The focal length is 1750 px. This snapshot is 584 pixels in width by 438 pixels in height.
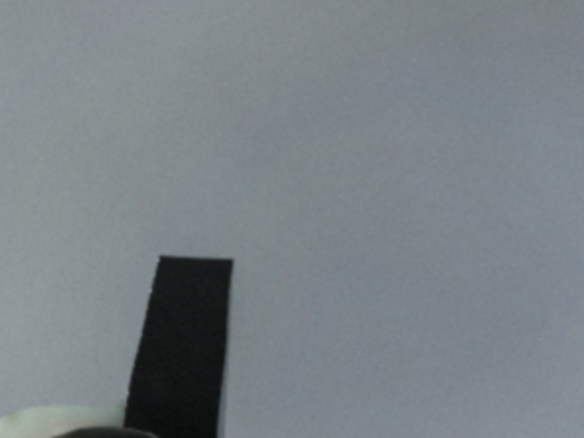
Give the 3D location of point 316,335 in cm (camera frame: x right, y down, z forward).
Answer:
(0.3, 1.6, 23.6)

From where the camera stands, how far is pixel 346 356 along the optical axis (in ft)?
0.778

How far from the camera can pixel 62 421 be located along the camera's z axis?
136 mm

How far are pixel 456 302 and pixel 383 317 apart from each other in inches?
0.40

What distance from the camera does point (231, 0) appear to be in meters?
0.223

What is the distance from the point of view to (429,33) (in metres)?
0.226

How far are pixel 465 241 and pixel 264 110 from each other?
3.2 centimetres

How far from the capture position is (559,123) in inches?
9.05

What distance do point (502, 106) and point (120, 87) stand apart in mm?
50

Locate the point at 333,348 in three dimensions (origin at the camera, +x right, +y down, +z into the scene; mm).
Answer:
(6, 17, 237)

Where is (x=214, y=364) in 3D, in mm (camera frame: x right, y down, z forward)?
(-6, 12, 142)

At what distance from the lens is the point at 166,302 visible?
0.501 ft

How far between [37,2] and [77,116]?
0.61 inches

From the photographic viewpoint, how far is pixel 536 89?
0.750 ft

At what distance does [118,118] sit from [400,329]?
0.156 ft

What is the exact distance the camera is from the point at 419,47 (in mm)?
226

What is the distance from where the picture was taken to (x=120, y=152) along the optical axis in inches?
8.97
